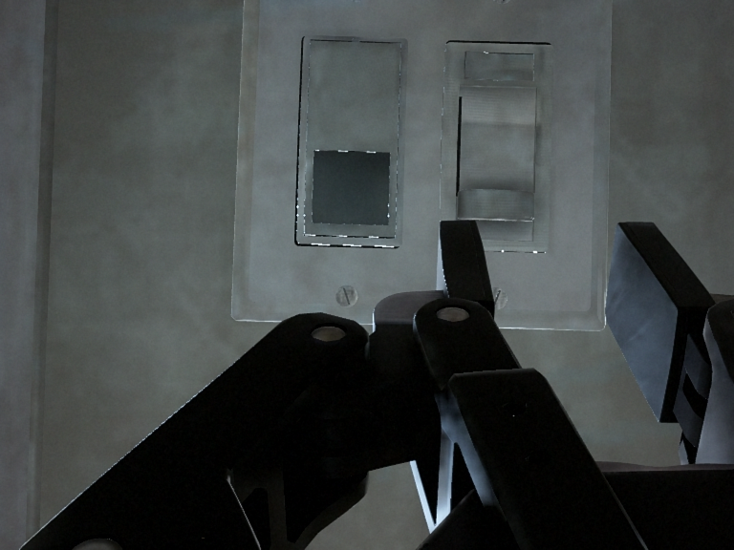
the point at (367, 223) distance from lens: 10.4 in.
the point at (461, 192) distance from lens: 10.3 in.
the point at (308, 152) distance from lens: 10.5 in.
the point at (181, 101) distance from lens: 10.8 in.
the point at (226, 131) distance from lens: 10.7 in.
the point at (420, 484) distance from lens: 5.0 in.
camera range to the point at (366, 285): 10.4 in.
